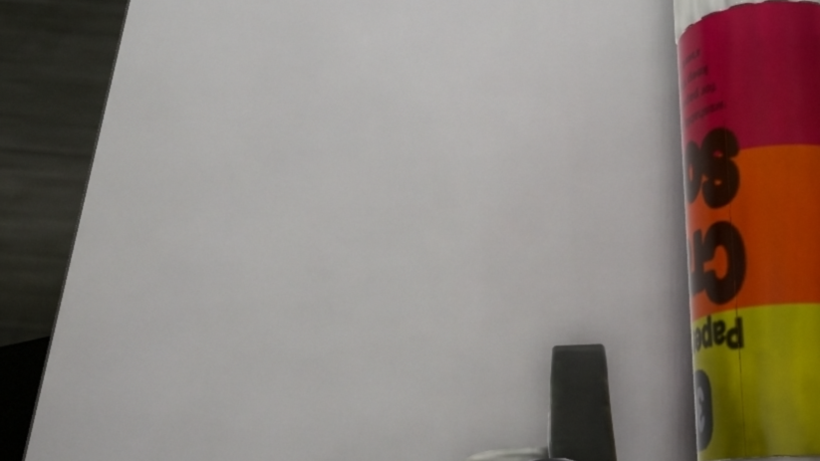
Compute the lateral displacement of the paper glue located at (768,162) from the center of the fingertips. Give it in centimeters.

left: 0.1 centimetres

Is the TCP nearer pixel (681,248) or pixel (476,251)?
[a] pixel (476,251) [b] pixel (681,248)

b

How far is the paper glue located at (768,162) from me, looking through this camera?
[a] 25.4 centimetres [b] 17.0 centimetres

b

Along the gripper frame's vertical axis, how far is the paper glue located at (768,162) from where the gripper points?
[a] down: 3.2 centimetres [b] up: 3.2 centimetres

b

